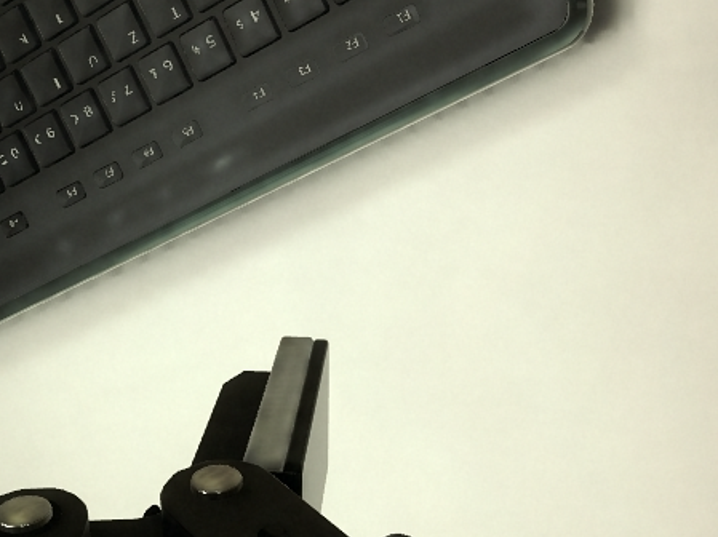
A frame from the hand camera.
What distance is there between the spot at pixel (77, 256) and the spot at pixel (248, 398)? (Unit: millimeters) 272 millimeters
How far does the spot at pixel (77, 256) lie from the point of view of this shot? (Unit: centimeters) 39.9 centimeters
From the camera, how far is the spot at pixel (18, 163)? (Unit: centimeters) 39.6 centimeters
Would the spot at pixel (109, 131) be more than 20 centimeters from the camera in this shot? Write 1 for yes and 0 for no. 1
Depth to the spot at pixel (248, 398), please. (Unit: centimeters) 14.3 centimeters
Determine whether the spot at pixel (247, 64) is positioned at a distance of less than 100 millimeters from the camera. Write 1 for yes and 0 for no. 0
